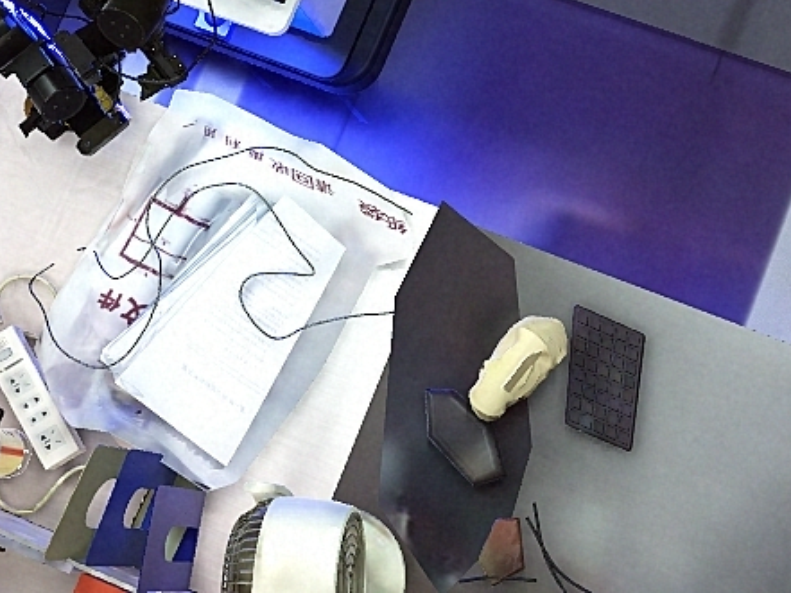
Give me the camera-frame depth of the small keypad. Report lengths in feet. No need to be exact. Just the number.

7

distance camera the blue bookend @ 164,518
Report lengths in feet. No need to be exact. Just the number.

7

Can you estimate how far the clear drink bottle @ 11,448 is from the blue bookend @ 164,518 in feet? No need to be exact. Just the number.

1

